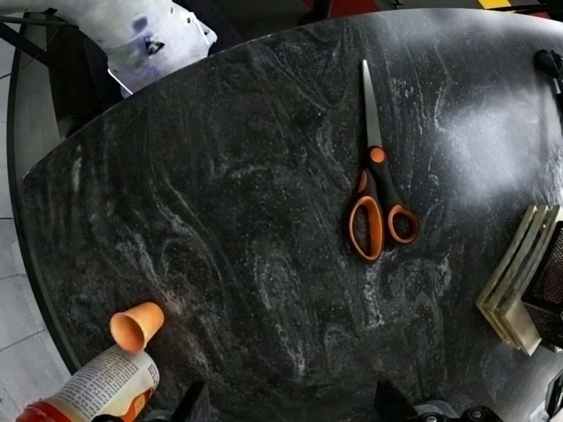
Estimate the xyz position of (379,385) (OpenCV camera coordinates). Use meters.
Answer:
(0.049, 0.088, 0.103)

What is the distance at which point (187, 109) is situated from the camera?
244 millimetres

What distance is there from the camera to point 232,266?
0.792ft

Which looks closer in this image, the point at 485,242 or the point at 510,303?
the point at 510,303

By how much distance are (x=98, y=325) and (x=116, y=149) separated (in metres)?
0.21

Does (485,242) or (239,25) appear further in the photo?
(239,25)

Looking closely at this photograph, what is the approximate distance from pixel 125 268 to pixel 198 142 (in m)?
0.16

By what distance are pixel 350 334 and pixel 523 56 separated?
0.51 m

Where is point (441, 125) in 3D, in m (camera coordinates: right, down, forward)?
(0.179, -0.096, 0.241)

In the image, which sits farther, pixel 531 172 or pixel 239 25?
pixel 239 25

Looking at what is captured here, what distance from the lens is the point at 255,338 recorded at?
9.46 inches

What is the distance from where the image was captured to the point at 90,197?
24.4cm

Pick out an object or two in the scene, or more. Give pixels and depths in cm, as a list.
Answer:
- black pen holder [539,302]: 15.2 cm
- small orange cup [128,322]: 21.8 cm
- small wooden crate [522,325]: 17.9 cm
- scissors [375,167]: 23.2 cm

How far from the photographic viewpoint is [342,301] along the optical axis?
0.24 m

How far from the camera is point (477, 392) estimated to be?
235mm

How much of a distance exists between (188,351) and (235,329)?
0.06 metres

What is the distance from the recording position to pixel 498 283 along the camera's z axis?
9.36 inches

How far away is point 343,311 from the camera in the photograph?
24.0 cm
